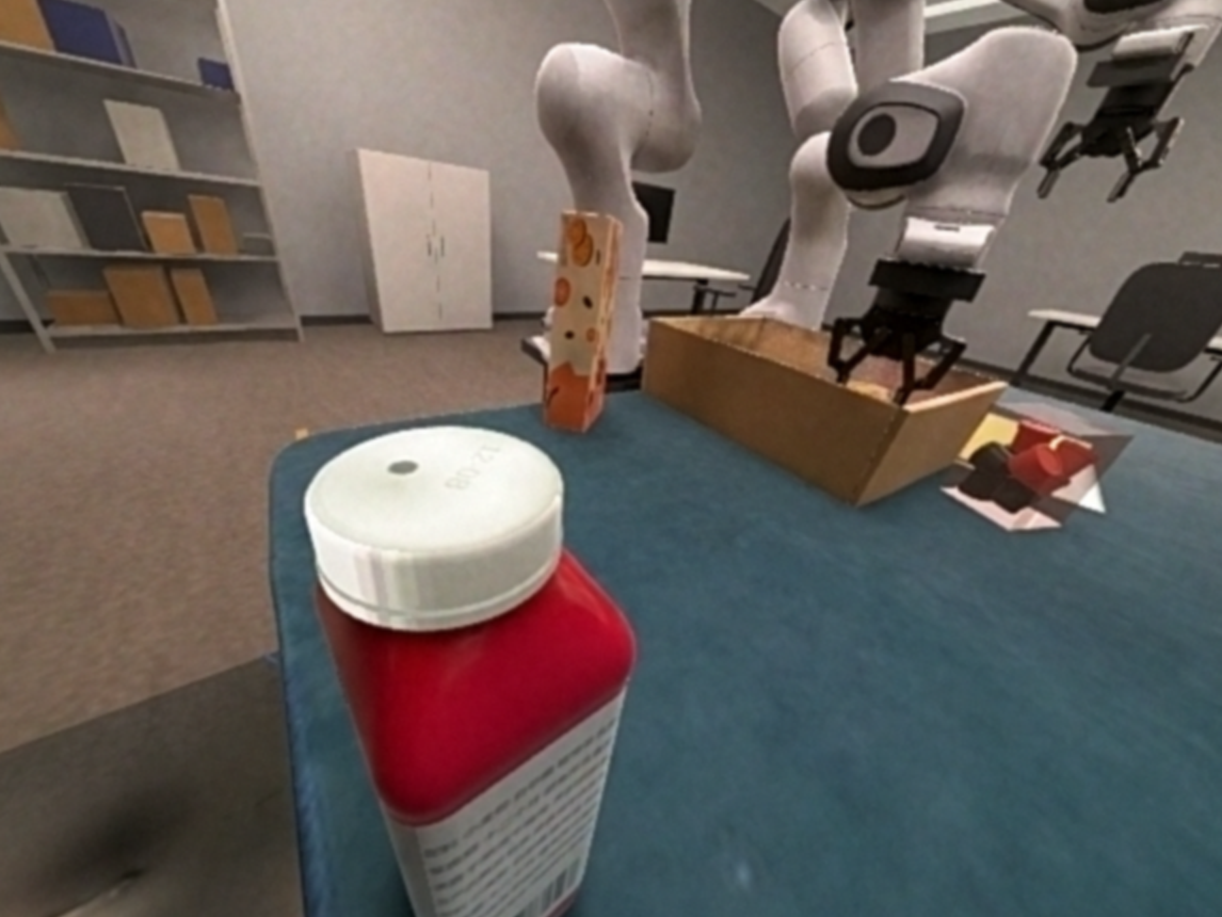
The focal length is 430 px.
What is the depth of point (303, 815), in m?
0.180
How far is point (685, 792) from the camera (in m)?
0.203
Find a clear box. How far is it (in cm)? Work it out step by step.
Pixel: (1020, 489)
Opposite edges: (999, 524), (1067, 412)
Span in pixels = sqrt((1067 - 999)**2 + (524 - 412)**2) = 131 px
True span ~ 13.2 cm
Distance = focal length * true span / span in pixels = 430 * 13.2 / 131 = 43.3 cm
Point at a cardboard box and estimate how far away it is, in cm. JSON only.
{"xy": [866, 444], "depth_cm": 41.7}
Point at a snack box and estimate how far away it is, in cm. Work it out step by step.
Pixel: (572, 335)
Opposite edges: (568, 428), (592, 213)
Span in pixels = sqrt((592 - 568)**2 + (428 - 213)**2) = 216 px
True span ~ 22.4 cm
Distance = focal length * true span / span in pixels = 430 * 22.4 / 216 = 44.6 cm
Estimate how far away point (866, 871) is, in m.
0.184
